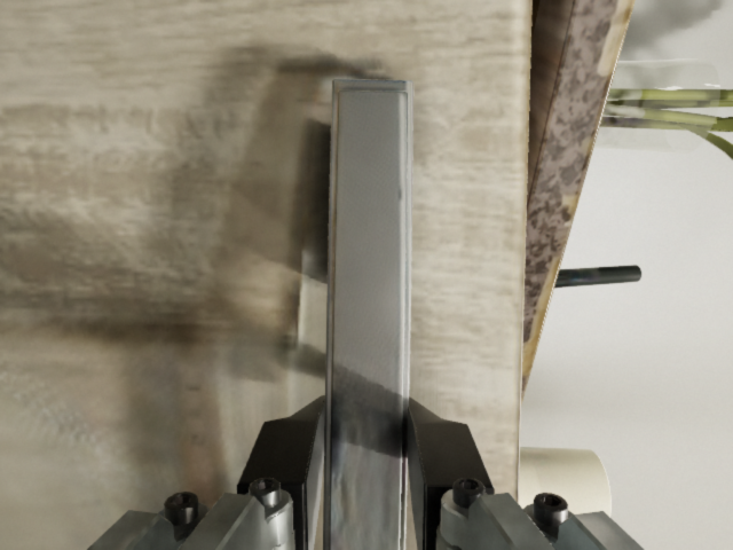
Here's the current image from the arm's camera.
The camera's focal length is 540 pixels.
1. If the gripper were to line up with point x=136, y=33, would it shift left or right?
left
2. How far left or right should I steer the arm to line up with point x=478, y=424? I need it in centimeters. A rough figure will do.
3 right
3. How far does the camera sit from point x=478, y=424? I need it in centimeters. A rough figure will do. Just the number.
17
